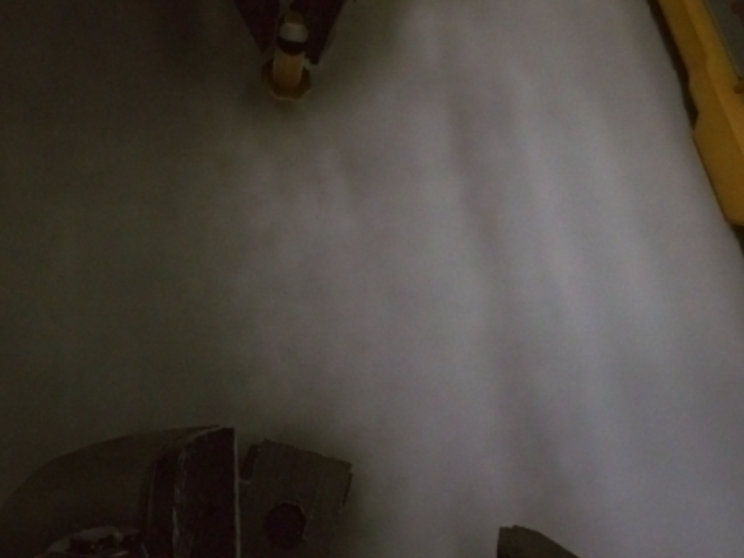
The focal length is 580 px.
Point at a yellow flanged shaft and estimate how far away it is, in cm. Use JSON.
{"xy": [287, 73], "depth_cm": 20.7}
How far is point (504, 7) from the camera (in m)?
0.295
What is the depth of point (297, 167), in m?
0.225
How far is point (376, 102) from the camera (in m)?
0.249
